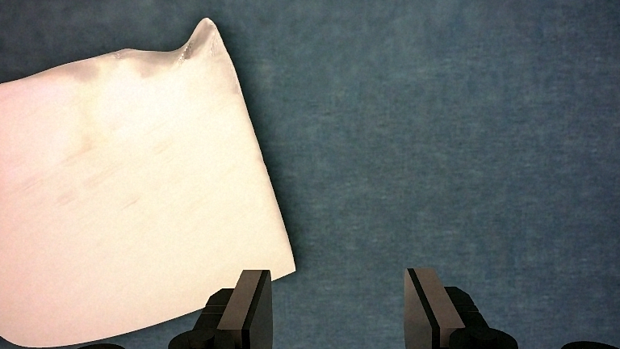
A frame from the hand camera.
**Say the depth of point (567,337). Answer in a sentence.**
That's 51.4 centimeters.

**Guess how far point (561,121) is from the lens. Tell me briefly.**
Looks like 47.9 centimeters.

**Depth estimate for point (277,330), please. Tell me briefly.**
About 51.8 centimeters.

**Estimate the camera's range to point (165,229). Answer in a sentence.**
I'd say 46.8 centimeters.

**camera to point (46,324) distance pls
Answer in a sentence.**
The depth is 49.9 centimeters.

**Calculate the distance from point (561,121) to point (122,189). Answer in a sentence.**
It's about 35.0 centimeters.

